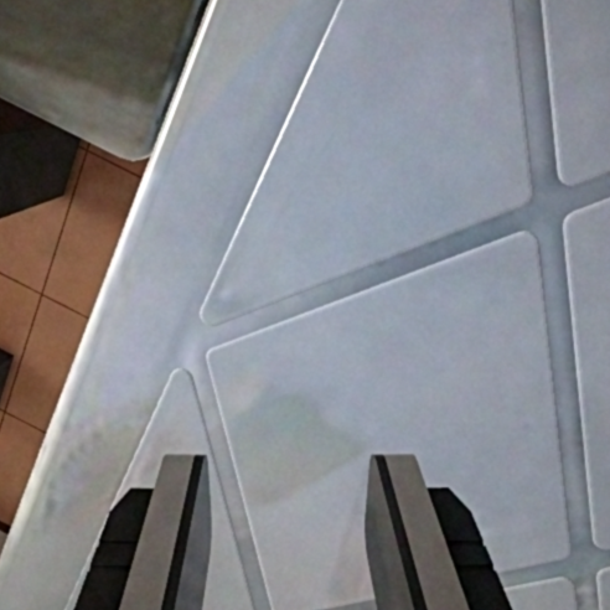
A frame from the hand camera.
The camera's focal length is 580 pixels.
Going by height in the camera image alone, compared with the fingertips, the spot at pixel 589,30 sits higher.
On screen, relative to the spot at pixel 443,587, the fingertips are higher.
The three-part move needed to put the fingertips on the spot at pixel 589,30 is 7.3cm right, 7.3cm up and 8.2cm forward.
